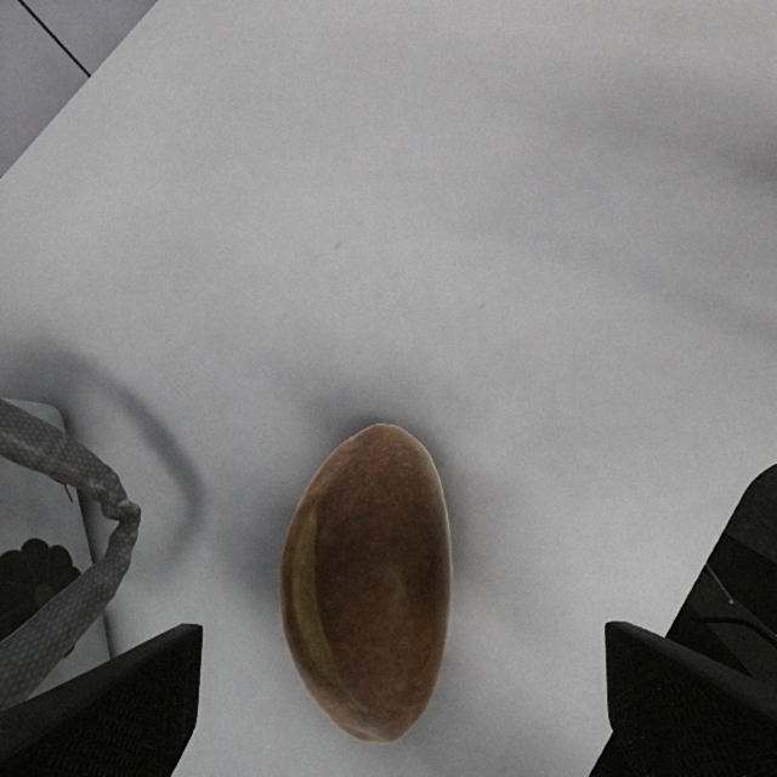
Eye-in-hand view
<question>Before grasping, in my camera's picture, do I need to go up or down to point straight at pixel (180, 491)?
A) down B) up</question>
<answer>B</answer>
<question>fingertips to pixel (510, 528), forward component along the gripper's axis only?
A) 0.043 meters B) 0.082 meters C) 0.022 meters</question>
<answer>B</answer>
<question>how far in front of the tool tip is pixel (180, 491), along the approach
A) 0.124 meters B) 0.242 meters</question>
<answer>A</answer>
<question>Find the left/right offset of pixel (180, 491) relative to the tips of the gripper.
A) left 0.120 meters B) right 0.120 meters</question>
<answer>A</answer>
<question>gripper-frame offset to pixel (319, 444)?
A) left 0.040 meters / up 0.045 meters / forward 0.111 meters B) right 0.040 meters / down 0.045 meters / forward 0.111 meters C) left 0.040 meters / down 0.045 meters / forward 0.111 meters D) right 0.040 meters / up 0.045 meters / forward 0.111 meters</question>
<answer>A</answer>
<question>State the up/down offset of pixel (510, 528) from the gripper's pointing line in the gripper frame. In m, please.</question>
<answer>up 0.009 meters</answer>
<question>What lateral offset do the fingertips have to make up to be aligned with pixel (510, 528)?
A) right 0.052 meters B) left 0.052 meters</question>
<answer>A</answer>
